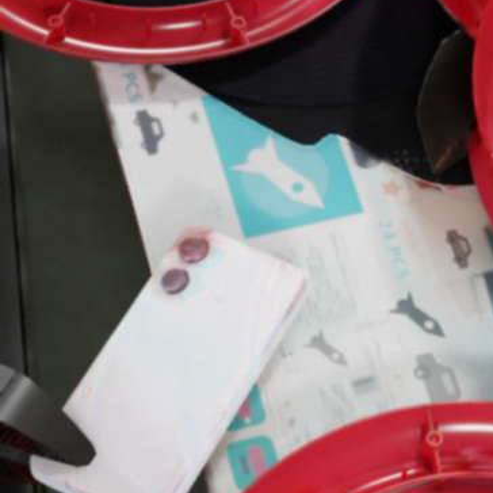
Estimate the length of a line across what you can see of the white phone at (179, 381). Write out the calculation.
True span ≈ 7.7 cm
Edge pixels: (109, 338), (235, 415)
Apparent span = sqrt((235 - 109)^2 + (415 - 338)^2) = 148 px
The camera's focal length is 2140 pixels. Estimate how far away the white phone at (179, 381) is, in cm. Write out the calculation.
Depth = focal length * true span / apparent span = 2140 * 7.7 / 148 = 111.3 cm
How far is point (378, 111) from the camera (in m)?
1.225
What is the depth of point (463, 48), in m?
1.222
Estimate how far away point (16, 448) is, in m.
1.040
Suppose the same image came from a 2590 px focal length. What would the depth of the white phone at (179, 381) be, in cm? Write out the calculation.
Depth = focal length * true span / apparent span = 2590 * 7.7 / 148 = 134.8 cm
